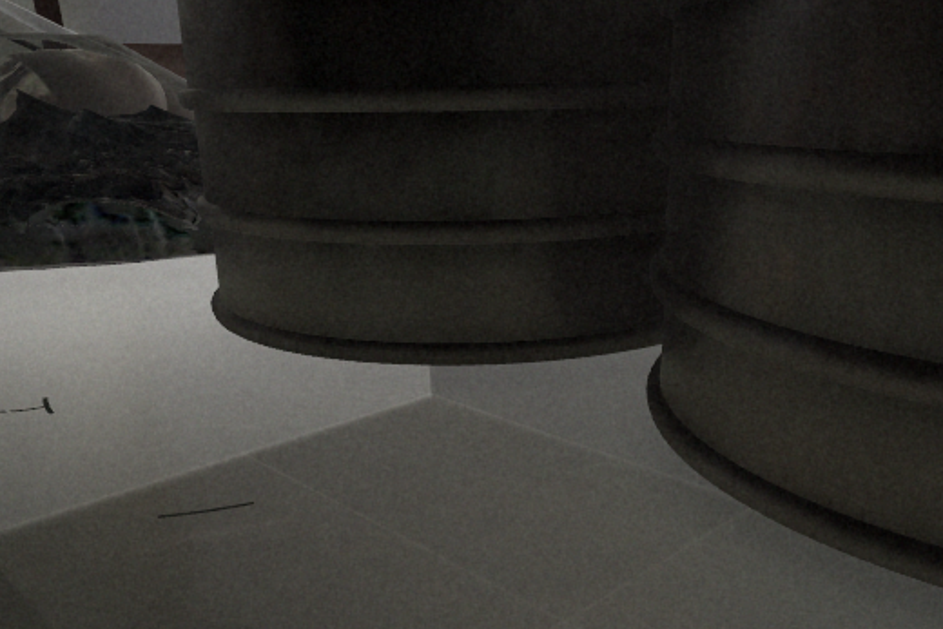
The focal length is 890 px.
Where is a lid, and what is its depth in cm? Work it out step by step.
Location: (497, 156)
Edge pixels: (431, 110), (433, 244)
Apparent size = √((433 - 431)² + (244 - 110)²) = 134 px
Actual size ≈ 2.6 cm
Depth = focal length × actual size / apparent size = 890 × 2.6 / 134 = 17.3 cm
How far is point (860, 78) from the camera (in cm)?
10.0
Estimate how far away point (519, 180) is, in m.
0.18
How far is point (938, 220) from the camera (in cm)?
9.8
